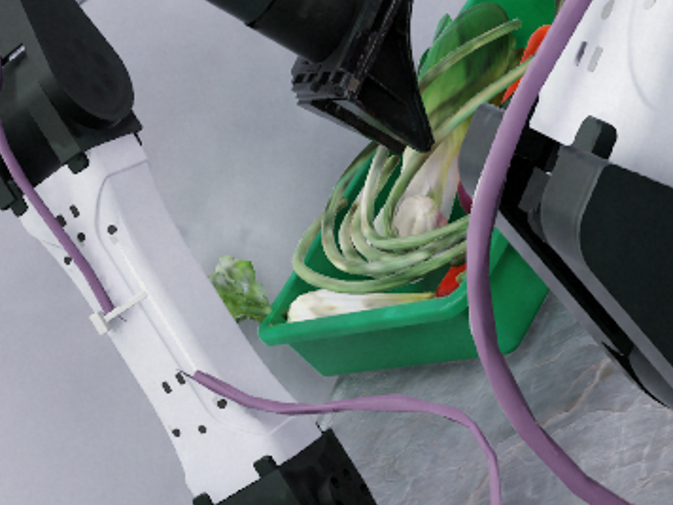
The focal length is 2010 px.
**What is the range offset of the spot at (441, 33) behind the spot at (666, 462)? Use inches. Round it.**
17

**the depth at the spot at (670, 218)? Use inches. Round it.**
19

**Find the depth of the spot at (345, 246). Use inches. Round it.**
56

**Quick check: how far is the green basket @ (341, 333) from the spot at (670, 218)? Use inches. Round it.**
35

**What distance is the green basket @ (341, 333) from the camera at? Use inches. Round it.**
54

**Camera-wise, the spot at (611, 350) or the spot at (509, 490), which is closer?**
spot at (611, 350)

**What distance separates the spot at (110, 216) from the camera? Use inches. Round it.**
42

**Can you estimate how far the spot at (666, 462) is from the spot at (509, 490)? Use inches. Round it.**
5

